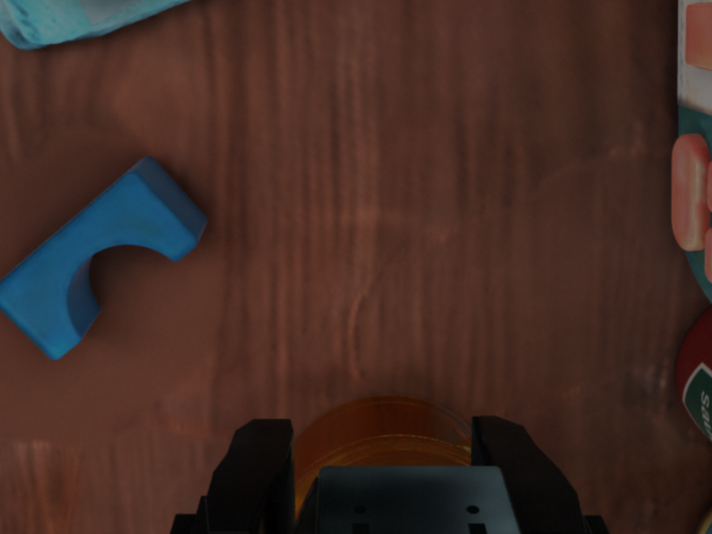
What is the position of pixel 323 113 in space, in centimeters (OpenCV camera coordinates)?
(-1.1, -5.2, 29.4)

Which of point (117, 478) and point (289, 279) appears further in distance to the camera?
point (117, 478)

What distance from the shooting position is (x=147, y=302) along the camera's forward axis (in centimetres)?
31.1

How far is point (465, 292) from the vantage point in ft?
1.036

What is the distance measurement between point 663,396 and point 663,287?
4.4 cm

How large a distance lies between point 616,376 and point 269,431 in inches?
7.16

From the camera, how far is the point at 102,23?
27.4cm

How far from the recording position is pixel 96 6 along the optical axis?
0.272 metres

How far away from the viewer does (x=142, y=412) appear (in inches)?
12.75

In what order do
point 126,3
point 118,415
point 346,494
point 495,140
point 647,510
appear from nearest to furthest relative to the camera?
point 346,494 < point 126,3 < point 495,140 < point 118,415 < point 647,510

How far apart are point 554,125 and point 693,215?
5.6 centimetres

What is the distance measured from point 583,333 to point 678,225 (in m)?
0.057

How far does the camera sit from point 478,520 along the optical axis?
120mm

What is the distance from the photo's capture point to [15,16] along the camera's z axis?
0.272 m

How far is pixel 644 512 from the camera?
0.347 m

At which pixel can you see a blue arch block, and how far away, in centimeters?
(56, 303), 27.8 centimeters

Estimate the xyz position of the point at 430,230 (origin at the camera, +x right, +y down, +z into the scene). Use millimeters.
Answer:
(26, -13, 308)

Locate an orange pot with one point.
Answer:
(361, 416)

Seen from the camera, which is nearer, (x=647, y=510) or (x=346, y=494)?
(x=346, y=494)
